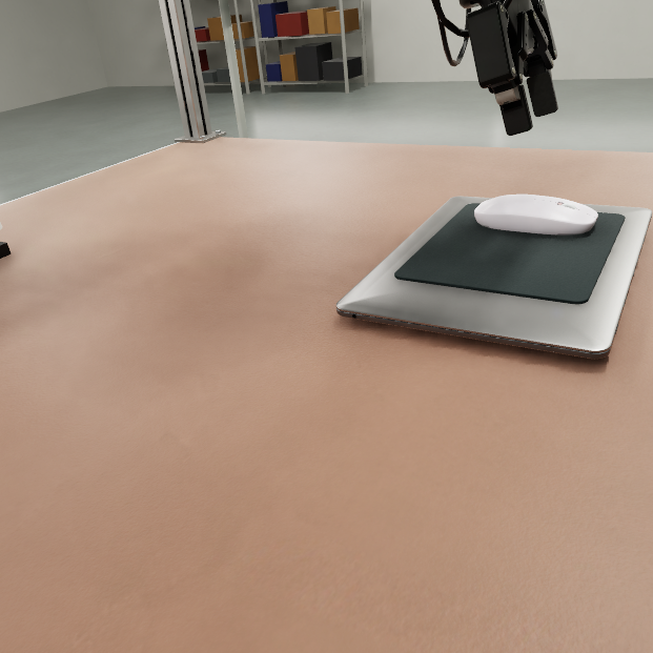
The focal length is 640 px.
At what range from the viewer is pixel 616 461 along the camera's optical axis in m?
0.364

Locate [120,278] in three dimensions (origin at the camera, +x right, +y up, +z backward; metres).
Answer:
(-0.215, 0.050, -0.671)

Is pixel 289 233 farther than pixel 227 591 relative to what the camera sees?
Yes

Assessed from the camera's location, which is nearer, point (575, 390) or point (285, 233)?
point (575, 390)

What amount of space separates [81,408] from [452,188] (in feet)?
1.823

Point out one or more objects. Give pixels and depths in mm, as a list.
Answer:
- white mouse (551, 215): 605 mm
- silver laptop (549, 326): 469 mm

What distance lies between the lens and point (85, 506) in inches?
14.60

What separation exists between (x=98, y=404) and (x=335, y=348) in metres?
0.180

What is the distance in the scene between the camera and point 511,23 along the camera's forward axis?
0.533 metres

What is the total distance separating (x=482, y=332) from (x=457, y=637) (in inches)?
9.52

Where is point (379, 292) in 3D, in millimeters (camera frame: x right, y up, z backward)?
(44, 28, -544)

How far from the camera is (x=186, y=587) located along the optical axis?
1.030 feet

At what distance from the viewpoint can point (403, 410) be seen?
42.4 cm

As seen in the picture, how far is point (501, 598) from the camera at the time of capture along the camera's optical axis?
0.292 meters

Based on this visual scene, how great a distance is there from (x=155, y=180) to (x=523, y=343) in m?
0.731

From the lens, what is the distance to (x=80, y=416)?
45.2 cm

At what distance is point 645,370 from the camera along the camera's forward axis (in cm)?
43.8

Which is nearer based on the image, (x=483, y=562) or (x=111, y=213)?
(x=483, y=562)
